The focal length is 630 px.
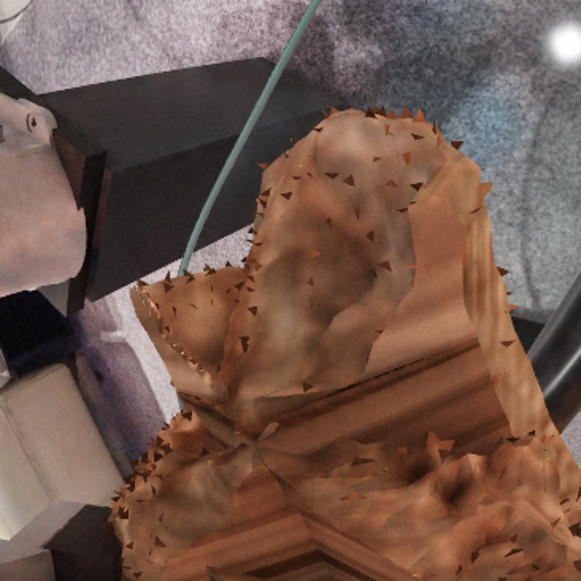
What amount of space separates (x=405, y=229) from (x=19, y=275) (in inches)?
18.77

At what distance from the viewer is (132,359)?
123.9 centimetres

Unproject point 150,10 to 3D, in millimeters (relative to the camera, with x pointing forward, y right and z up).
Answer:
(885, -224, 418)

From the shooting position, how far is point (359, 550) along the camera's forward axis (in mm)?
55

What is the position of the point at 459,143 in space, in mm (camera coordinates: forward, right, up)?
(59, 17, 14)

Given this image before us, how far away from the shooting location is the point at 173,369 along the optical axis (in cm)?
7.7

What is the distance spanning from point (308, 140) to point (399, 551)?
5.1cm

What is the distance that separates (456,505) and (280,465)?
0.017 meters

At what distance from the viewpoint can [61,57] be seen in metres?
1.042

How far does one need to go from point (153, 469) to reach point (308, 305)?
1.14 inches

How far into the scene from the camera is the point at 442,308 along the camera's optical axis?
57 millimetres

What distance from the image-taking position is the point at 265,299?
0.245 ft

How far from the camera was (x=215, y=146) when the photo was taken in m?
0.583

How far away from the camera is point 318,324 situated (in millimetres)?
67

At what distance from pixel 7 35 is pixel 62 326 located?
1.970 ft

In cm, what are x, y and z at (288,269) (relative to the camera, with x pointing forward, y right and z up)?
(7.4, 0.0, 0.2)

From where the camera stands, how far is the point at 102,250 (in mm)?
534

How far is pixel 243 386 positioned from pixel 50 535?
3.6 cm
